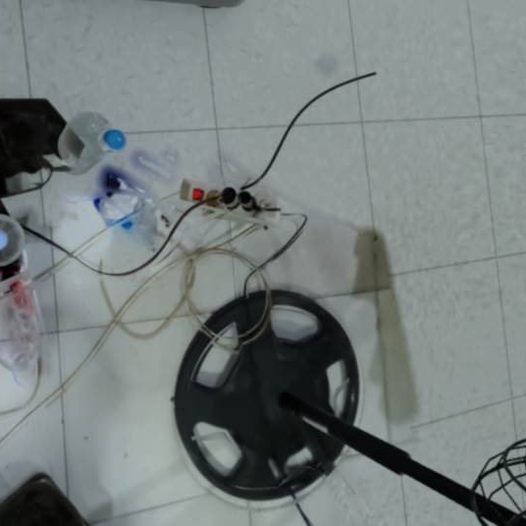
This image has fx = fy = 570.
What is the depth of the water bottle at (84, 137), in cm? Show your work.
Actual span ≈ 9.0 cm
Opposite edges: (72, 117), (99, 160)
Apparent span = √((99 - 72)² + (160 - 117)²) = 51 px
Depth = focal length · actual span / apparent span = 570 · 9.0 / 51 = 100.6 cm
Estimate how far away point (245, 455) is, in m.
1.309
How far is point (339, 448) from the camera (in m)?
1.408
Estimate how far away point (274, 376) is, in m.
1.322
